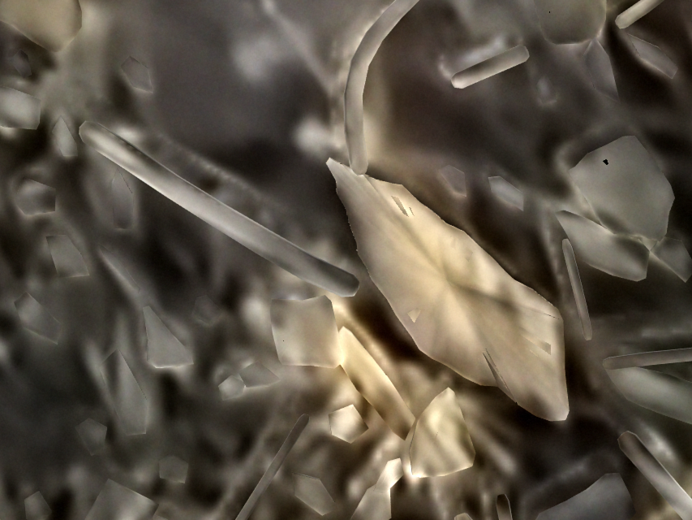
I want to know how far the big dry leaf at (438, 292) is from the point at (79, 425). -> 8.2 cm
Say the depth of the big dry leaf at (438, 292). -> 43.1 cm
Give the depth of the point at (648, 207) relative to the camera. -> 43.2 cm
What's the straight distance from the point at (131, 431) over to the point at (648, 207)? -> 12.1 cm
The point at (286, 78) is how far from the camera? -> 46.6 cm
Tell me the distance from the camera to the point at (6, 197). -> 46.7 cm
